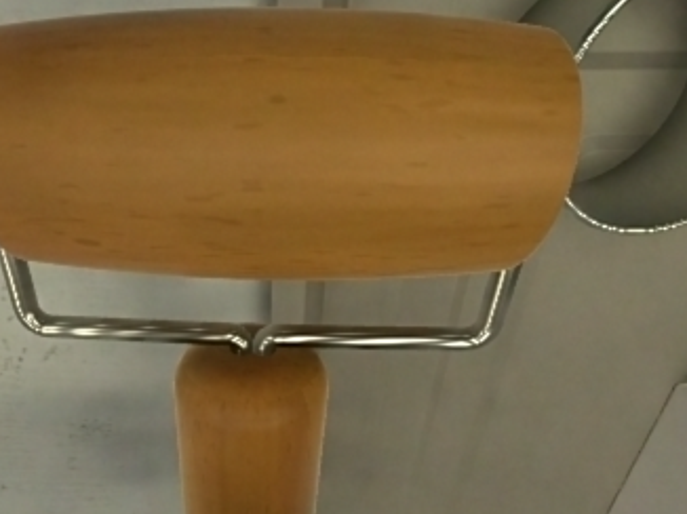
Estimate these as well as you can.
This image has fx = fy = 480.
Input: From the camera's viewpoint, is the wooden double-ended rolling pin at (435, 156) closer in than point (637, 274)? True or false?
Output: True.
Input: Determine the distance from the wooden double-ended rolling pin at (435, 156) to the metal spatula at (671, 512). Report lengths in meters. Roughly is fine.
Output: Around 0.28 meters.
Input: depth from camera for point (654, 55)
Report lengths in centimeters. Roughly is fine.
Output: Around 16 centimeters.
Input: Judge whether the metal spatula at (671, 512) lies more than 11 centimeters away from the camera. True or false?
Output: True.
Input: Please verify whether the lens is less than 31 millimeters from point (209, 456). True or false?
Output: False.
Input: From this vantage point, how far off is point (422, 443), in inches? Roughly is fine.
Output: Around 8 inches.
